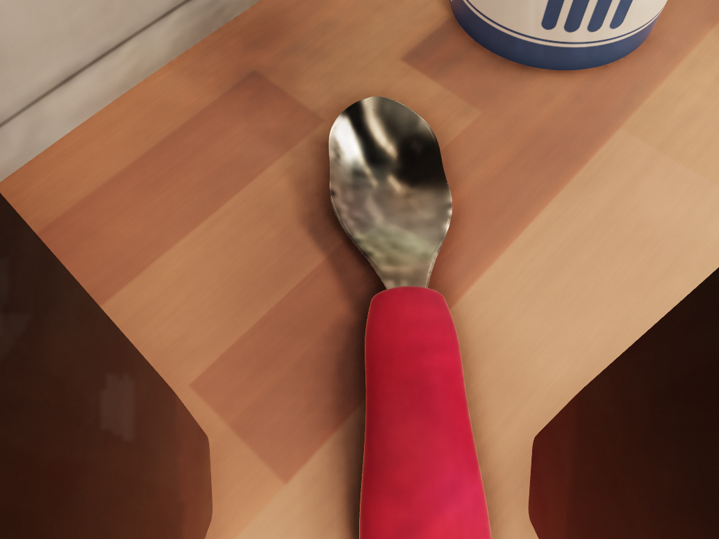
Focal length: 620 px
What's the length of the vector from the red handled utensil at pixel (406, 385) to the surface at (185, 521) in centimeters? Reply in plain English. Straight-line distance, the red handled utensil at pixel (406, 385) to the surface at (185, 521): 5.6 cm.
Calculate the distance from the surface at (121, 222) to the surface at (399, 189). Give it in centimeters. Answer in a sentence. The distance of the surface at (121, 222) from the surface at (399, 189) is about 6.9 cm.
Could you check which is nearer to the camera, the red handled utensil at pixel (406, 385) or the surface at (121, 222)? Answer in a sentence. Checking the red handled utensil at pixel (406, 385) against the surface at (121, 222), the one with less depth is the red handled utensil at pixel (406, 385).
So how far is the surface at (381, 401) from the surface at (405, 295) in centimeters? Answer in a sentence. The 3D distance between the surface at (381, 401) and the surface at (405, 295) comes to 2.4 cm.
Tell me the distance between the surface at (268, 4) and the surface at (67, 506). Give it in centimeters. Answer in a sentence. Measured point to point, the surface at (268, 4) and the surface at (67, 506) are 17.6 cm apart.
